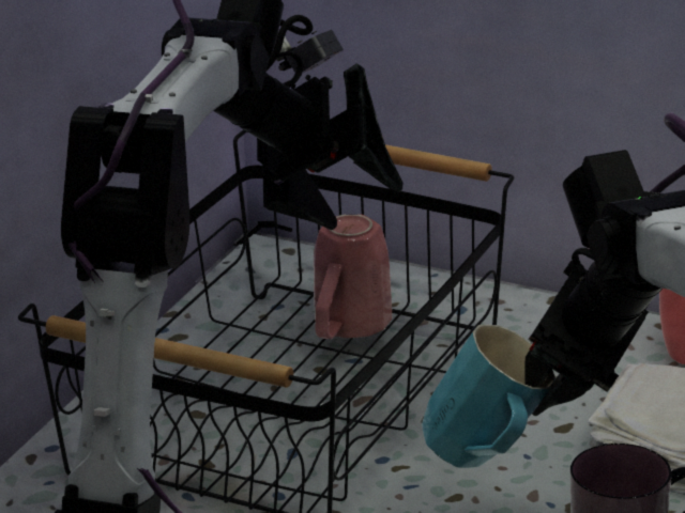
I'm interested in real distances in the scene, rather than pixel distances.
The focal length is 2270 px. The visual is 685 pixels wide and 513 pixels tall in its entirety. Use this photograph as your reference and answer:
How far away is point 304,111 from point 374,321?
30.4 cm

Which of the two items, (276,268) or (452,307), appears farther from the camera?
(276,268)

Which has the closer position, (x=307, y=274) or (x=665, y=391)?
(x=665, y=391)

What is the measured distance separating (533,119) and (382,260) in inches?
9.70

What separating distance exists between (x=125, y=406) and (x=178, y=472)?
269 mm

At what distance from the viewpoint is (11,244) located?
2233 millimetres

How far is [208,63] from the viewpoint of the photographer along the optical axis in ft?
6.471

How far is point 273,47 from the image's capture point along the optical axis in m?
2.139

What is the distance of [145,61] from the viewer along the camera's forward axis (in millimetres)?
2397

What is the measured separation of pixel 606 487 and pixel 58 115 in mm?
658

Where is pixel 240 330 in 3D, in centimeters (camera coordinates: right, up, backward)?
(-11.0, -8.0, -244.2)

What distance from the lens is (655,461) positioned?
2.055 m

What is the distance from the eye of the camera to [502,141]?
8.132 feet

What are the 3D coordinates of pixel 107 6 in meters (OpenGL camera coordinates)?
(-0.239, 0.254, -2.310)

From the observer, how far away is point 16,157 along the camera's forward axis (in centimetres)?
221.2

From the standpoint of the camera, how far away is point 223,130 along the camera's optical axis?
2582 millimetres

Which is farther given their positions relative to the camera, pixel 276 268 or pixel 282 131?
pixel 276 268

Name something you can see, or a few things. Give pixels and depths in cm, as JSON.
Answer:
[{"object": "pink cup", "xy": [359, 275], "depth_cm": 233.4}, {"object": "light blue cup", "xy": [481, 408], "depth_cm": 194.2}, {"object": "black wire dish rack", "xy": [274, 377], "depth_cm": 197.6}]
